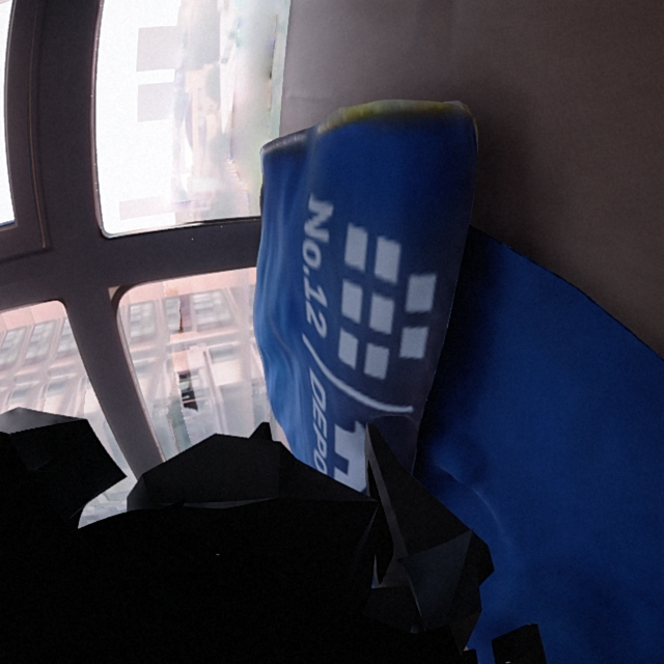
Between the folded blue shirt at pixel (384, 225) and pixel (558, 296), the one that comes first in depth is pixel (558, 296).
Between pixel (299, 173) and pixel (552, 621), the one that comes first in depth is pixel (552, 621).
Between pixel (306, 242) and pixel (361, 189), the one that comes first in depth is pixel (361, 189).
From the lens, pixel (557, 638) is about 12.0 cm away.
From the lens, pixel (418, 371) is about 17.9 cm away.
